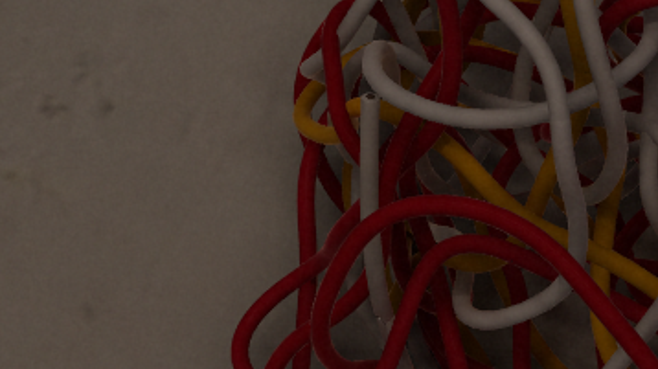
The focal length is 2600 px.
What's the depth of the red cable at (434, 206) in this frame?
Answer: 28.3 centimeters.
Work out how far the surface at (313, 292) is from the camera's viewpoint.
Answer: 33.3 centimeters.
What's the camera depth reading for the surface at (41, 314)?
Answer: 35.2 centimeters.
If you measured from the camera, would the surface at (30, 278) or the surface at (607, 270) be closer?
Answer: The surface at (607, 270).
